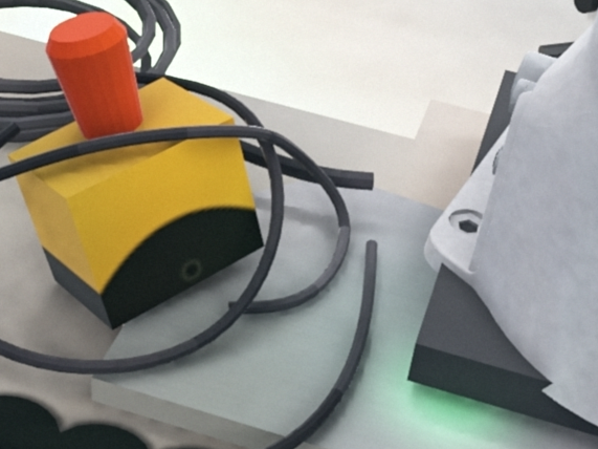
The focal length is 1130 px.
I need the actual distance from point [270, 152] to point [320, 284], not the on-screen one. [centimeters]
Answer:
approx. 5.6 centimeters
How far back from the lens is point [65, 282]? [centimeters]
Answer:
approx. 44.7 centimeters
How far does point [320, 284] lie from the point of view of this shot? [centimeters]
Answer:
approx. 44.8 centimeters
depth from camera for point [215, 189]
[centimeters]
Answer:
approx. 42.6 centimeters
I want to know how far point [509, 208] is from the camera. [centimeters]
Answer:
approx. 39.8 centimeters
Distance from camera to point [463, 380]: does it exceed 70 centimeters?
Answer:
no
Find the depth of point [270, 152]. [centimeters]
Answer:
approx. 44.2 centimeters
